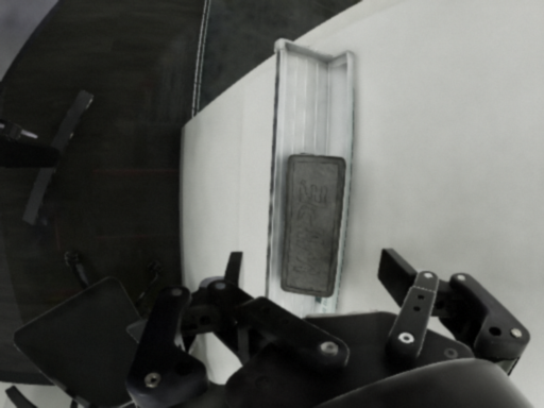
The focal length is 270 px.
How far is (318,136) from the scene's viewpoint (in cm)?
26.1

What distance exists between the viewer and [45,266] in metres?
0.95

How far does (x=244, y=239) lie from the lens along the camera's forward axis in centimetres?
47.6

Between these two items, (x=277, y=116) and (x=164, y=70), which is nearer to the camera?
(x=277, y=116)

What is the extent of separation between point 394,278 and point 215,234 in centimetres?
62.6

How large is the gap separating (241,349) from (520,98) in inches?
8.02

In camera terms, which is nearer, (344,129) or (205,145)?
(344,129)

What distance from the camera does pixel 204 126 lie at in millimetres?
815

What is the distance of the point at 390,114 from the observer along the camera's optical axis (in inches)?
7.87

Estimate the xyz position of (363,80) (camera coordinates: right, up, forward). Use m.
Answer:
(0.086, 0.116, 0.222)

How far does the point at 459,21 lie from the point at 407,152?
114 millimetres

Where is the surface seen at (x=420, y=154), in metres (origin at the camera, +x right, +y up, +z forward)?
(0.112, 0.037, 0.178)

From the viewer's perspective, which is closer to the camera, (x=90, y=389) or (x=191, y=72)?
(x=90, y=389)

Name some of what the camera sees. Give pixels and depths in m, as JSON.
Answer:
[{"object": "office chair", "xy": [100, 325], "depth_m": 0.712}, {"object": "eraser", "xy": [301, 264], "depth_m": 0.232}]

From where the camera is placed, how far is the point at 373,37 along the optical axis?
8.03 inches

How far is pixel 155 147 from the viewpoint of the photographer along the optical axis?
117.8 centimetres

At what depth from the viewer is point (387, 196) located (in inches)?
8.21

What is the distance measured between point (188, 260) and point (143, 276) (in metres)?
0.34
